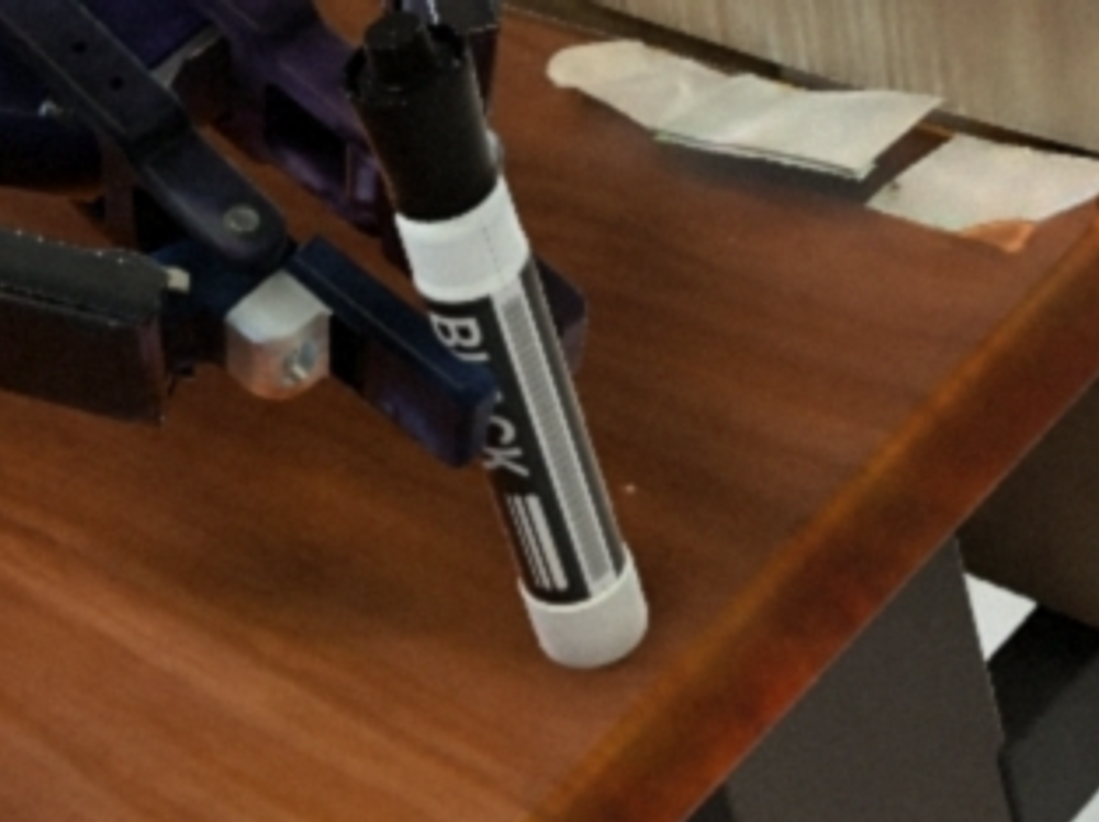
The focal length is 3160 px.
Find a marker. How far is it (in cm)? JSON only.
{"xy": [575, 512], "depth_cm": 48.8}
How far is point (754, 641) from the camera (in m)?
0.512
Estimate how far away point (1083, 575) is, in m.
0.654
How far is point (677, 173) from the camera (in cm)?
58.9
